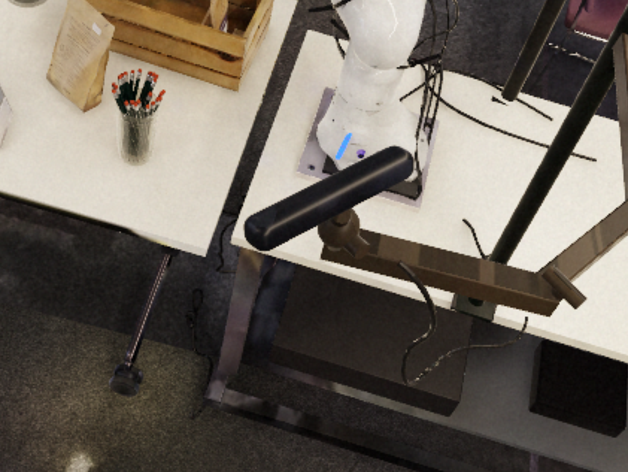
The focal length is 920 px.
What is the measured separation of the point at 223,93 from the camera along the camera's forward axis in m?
1.903

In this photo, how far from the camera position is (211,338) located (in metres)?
2.395

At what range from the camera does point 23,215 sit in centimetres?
251.2

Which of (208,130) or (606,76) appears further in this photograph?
(208,130)

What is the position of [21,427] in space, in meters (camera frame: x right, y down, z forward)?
(-0.694, 0.455, 2.161)

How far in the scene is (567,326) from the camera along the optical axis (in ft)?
5.544

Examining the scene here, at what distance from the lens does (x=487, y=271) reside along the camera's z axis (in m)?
0.888

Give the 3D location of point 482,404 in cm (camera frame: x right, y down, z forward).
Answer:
(42.1, 42.0, 232.2)

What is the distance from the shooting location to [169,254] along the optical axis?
233.2cm

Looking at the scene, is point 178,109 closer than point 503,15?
Yes

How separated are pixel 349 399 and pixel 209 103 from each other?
896 millimetres

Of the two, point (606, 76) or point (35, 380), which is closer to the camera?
point (606, 76)

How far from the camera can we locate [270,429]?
2.275 metres

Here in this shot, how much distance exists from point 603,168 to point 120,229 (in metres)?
1.002

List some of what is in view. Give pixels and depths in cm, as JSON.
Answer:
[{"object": "brown paper bag", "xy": [85, 26], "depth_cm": 172.9}]

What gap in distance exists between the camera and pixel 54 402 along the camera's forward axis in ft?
7.260

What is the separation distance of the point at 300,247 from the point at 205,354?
0.756 metres

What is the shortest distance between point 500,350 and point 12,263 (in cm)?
130.6
